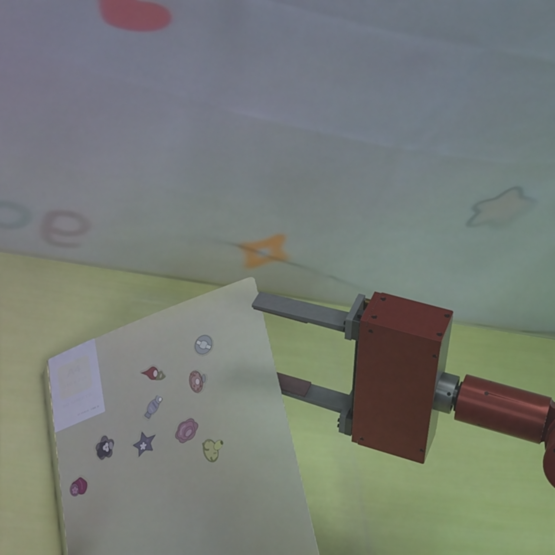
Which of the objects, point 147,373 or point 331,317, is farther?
point 147,373

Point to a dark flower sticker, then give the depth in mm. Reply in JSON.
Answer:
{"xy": [107, 445], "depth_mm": 1103}

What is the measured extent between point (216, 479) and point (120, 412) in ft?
0.47

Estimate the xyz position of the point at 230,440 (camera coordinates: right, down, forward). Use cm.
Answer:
(-4.6, 15.7, 104.9)

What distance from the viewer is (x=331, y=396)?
1.07m

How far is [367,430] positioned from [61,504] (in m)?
0.32

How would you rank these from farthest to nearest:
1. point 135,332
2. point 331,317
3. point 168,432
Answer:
1. point 135,332
2. point 168,432
3. point 331,317

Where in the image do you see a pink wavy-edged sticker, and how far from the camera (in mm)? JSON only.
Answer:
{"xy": [189, 429], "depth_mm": 1073}

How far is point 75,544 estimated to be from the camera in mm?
1066

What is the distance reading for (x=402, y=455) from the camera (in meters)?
1.04

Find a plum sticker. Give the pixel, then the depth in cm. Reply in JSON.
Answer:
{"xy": [79, 481], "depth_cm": 109.7}

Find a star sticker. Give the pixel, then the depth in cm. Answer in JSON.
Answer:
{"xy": [147, 440], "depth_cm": 108.6}

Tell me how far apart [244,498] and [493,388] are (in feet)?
0.82

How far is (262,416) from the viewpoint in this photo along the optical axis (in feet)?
3.44

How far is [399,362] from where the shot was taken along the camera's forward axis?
3.181 feet

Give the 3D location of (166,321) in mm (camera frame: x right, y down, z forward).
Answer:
(-117, 46, 1149)

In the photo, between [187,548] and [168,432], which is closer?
[187,548]

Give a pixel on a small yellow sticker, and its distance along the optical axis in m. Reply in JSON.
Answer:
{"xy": [209, 450], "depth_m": 1.053}

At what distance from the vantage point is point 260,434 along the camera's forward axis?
3.415ft

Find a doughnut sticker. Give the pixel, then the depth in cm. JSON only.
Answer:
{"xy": [197, 376], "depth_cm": 110.0}

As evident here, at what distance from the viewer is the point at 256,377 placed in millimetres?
1075

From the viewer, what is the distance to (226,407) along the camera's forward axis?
1.07m

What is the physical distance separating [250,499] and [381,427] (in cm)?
14.0
